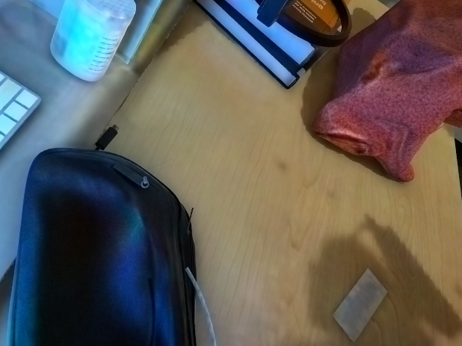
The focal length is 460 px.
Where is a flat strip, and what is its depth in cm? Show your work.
Location: (346, 312)
Edge pixels: (347, 295), (373, 314)
Size in pixels = sqrt((373 - 347)^2 + (314 - 295)^2) = 32 px
Real size ≈ 3.8 cm
Distance = focal length * real size / size in pixels = 460 * 3.8 / 32 = 54.6 cm
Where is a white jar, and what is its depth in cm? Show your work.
Location: (84, 28)
Edge pixels: (61, 10), (121, 40)
Size in pixels = sqrt((121 - 61)^2 + (40 - 10)^2) = 67 px
Real size ≈ 6.6 cm
Distance = focal length * real size / size in pixels = 460 * 6.6 / 67 = 45.3 cm
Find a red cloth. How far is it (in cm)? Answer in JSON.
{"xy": [388, 87], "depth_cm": 63.3}
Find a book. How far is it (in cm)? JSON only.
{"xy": [276, 62], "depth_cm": 68.4}
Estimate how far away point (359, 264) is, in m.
0.57
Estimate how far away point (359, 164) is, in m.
0.68
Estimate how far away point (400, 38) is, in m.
0.67
